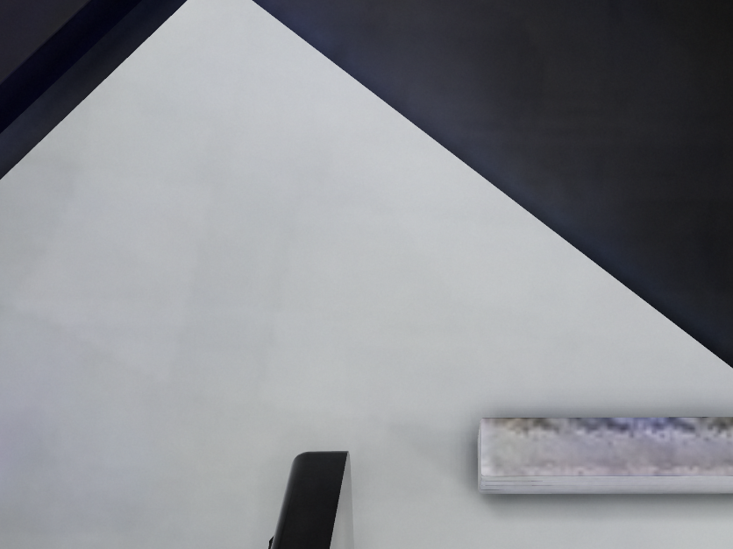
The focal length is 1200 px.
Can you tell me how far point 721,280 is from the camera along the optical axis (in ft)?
0.733

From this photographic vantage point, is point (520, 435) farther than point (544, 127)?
No

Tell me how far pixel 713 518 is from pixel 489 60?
0.100 m

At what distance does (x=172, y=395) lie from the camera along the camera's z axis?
0.217 m

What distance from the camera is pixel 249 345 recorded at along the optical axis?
21.9 cm

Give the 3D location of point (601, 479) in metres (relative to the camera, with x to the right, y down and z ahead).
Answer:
(0.039, 0.034, 0.194)

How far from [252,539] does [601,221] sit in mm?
88

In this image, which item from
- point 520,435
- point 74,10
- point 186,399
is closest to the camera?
point 520,435

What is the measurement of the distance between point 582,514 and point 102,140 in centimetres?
11.5

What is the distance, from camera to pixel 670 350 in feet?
0.701

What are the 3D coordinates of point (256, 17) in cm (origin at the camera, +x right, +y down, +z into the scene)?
(-2.2, -5.1, 24.1)

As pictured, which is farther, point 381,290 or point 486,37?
point 486,37

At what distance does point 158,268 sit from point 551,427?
7.9 centimetres

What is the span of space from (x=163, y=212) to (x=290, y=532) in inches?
4.30

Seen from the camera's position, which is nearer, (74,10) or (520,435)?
(520,435)

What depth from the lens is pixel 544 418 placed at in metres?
0.196

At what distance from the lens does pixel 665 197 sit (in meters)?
0.230

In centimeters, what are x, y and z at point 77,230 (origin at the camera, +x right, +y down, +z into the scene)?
(-5.4, -0.8, 22.9)

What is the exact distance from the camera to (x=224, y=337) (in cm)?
22.0

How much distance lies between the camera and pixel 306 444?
0.213m

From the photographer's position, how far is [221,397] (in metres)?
0.217

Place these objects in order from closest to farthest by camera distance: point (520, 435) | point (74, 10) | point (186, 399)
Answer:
1. point (520, 435)
2. point (186, 399)
3. point (74, 10)
